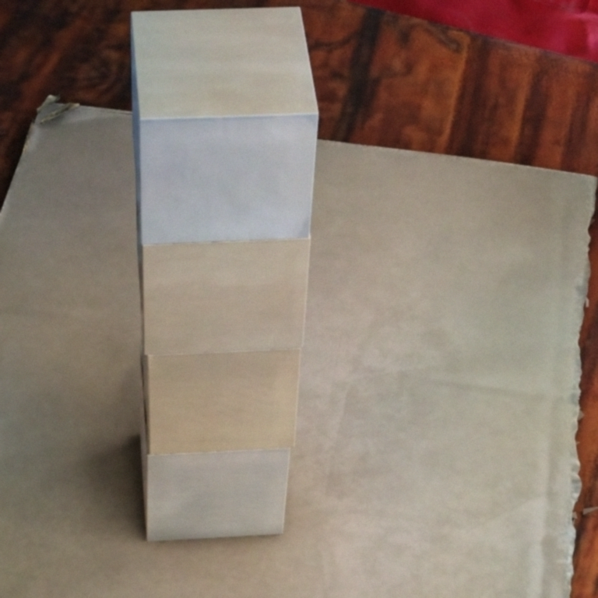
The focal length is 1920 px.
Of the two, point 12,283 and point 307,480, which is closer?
point 307,480

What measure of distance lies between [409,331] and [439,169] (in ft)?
0.365

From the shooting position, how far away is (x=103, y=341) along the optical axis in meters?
0.891

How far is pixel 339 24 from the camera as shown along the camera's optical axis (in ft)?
3.520

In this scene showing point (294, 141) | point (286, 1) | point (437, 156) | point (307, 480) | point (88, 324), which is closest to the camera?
point (294, 141)

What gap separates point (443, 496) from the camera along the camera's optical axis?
0.840 metres

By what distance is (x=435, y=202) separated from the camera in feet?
3.157

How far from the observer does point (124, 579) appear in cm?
80.2

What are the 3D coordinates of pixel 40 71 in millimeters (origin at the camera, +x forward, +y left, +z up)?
(1036, 140, 123)

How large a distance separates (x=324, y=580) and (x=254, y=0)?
401mm

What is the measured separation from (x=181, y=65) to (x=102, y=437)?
0.798 feet

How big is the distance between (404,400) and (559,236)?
0.439 feet

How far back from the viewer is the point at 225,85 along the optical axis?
655 mm

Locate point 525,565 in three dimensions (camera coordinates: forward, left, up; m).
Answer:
(0.818, -0.097, -0.114)

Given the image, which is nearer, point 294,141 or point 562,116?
point 294,141

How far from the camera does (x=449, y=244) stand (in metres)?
0.943

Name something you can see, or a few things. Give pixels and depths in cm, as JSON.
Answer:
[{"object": "wooden block", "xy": [248, 283], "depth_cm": 70.5}]

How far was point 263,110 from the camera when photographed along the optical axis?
2.123 ft
